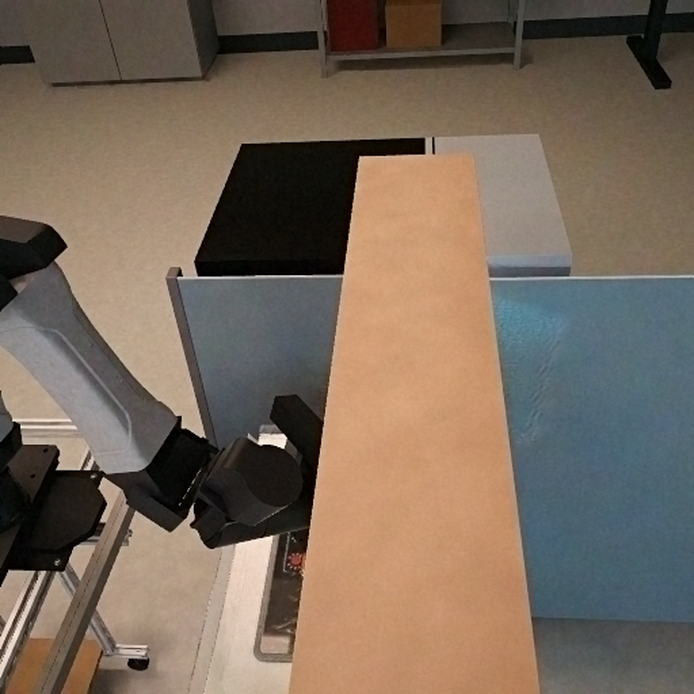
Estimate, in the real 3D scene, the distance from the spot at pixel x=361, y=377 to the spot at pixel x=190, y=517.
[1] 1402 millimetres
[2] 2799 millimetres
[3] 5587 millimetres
1
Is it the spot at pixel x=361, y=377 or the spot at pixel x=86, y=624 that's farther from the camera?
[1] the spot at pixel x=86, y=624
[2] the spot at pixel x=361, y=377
1
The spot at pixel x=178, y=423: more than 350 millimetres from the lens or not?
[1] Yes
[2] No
1
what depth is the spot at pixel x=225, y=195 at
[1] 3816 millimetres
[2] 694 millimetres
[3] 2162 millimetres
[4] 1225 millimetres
4
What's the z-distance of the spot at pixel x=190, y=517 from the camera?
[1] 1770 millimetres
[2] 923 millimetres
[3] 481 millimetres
1
